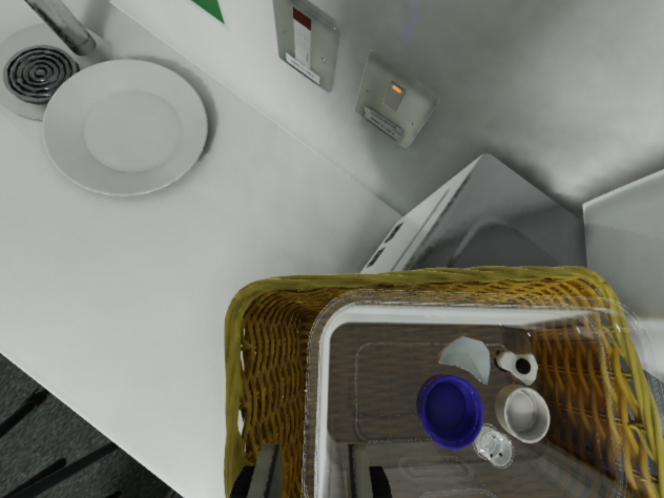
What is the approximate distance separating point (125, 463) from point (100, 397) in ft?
3.794

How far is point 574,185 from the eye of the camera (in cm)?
24.5

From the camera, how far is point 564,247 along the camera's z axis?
232mm

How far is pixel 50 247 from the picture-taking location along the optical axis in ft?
1.379

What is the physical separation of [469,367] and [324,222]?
0.356 metres

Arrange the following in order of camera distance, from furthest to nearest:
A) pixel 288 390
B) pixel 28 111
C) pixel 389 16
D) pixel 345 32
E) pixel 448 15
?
pixel 28 111 > pixel 345 32 > pixel 389 16 > pixel 448 15 > pixel 288 390

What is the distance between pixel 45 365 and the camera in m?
0.390

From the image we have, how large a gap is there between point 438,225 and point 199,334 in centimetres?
40.5

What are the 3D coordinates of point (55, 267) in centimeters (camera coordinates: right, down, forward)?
(-45.6, 3.0, 41.5)

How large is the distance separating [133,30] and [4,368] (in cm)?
156.9

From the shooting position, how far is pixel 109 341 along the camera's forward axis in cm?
40.4

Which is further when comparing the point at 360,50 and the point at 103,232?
the point at 103,232

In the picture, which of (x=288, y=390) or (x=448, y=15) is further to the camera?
(x=448, y=15)

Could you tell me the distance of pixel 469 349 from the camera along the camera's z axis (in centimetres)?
16.3

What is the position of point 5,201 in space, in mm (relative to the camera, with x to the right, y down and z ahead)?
(-551, -81, 426)

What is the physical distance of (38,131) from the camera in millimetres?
452

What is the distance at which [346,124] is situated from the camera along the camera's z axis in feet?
1.238
